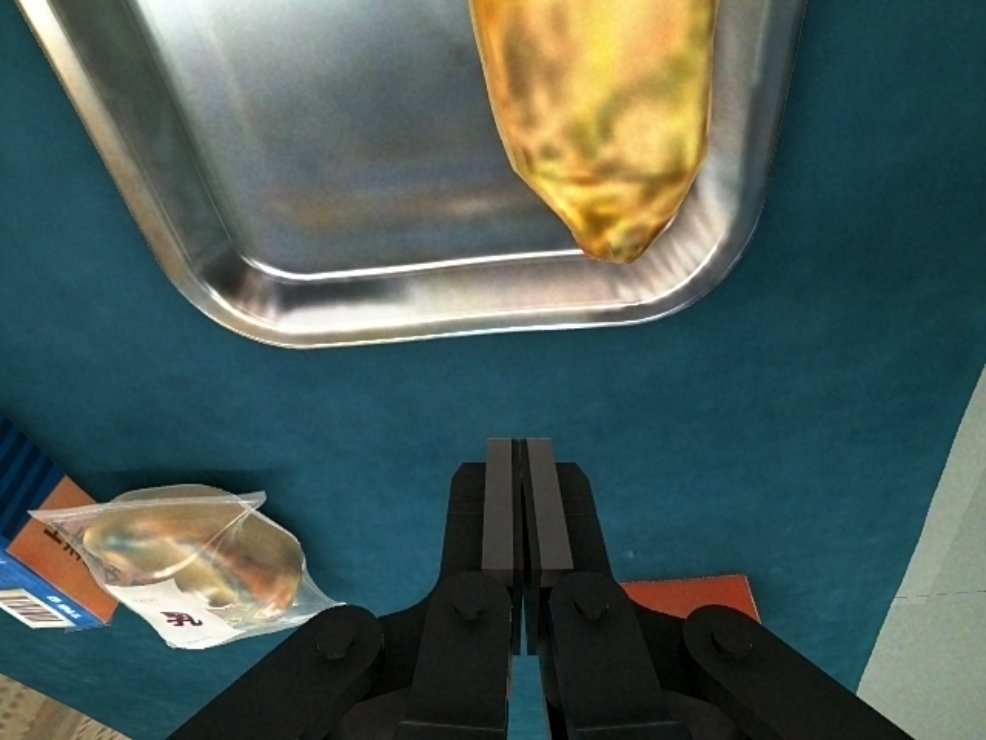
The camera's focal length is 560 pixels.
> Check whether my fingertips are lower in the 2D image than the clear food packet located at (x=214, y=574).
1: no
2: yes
1: no
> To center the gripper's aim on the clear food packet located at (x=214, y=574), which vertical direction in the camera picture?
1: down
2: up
1: down
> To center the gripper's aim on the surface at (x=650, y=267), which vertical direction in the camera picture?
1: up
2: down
1: up
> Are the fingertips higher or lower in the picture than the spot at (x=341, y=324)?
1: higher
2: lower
2: lower
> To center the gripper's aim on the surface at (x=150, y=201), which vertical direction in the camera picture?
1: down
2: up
2: up
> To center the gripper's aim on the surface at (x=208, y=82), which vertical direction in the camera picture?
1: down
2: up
2: up
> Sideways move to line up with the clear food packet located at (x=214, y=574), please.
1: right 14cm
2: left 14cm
2: left 14cm
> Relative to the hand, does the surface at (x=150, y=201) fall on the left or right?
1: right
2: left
2: left
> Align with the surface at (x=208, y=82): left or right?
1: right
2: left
2: left
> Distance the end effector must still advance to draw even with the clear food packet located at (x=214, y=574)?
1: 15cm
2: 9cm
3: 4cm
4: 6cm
2: 9cm
